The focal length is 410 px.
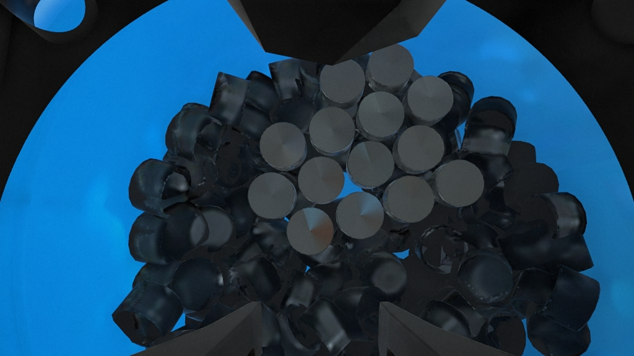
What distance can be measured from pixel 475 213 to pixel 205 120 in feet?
0.58

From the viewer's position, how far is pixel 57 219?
19.4cm

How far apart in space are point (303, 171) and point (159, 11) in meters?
0.11

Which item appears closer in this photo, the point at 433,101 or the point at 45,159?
the point at 45,159

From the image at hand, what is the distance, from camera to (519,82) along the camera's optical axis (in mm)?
253

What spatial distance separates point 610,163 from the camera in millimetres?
224

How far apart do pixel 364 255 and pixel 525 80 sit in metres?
0.14

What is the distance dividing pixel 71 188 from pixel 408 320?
17.6cm

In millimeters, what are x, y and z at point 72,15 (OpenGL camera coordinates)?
(-101, 67, -171)

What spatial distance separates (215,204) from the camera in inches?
10.32

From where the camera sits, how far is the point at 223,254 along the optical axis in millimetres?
279

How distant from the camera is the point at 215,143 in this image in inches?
9.84

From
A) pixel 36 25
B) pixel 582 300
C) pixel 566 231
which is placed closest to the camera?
pixel 36 25

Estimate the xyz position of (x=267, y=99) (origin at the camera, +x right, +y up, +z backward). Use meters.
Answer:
(-0.032, 0.051, -0.269)

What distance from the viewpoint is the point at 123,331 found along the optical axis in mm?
219

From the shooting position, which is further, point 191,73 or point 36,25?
point 191,73

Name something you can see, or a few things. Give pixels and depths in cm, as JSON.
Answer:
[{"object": "dark grey cap", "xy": [372, 169], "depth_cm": 24.5}]

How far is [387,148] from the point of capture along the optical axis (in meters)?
0.25
